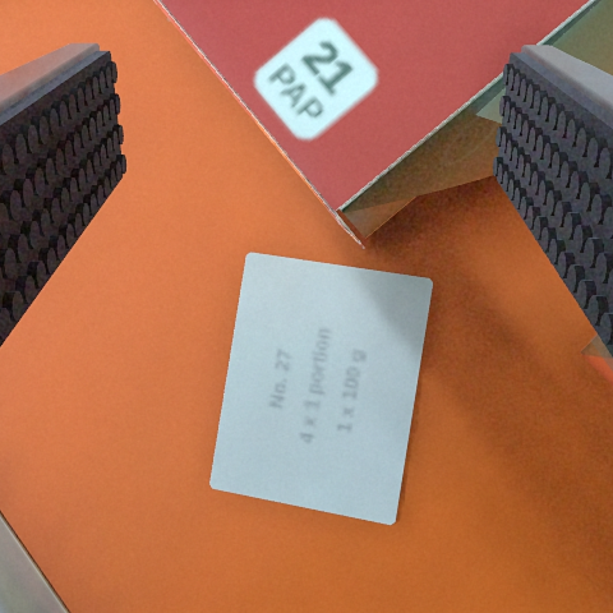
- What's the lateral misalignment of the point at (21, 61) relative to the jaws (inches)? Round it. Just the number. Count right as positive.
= -3
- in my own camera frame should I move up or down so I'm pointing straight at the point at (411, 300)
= down
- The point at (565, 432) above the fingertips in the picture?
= No
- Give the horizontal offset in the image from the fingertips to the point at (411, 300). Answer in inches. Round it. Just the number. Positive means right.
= 1
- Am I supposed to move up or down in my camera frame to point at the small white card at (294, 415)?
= down
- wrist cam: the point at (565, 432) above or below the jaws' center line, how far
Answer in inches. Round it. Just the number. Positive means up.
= -3
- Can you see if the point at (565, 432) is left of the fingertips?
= No
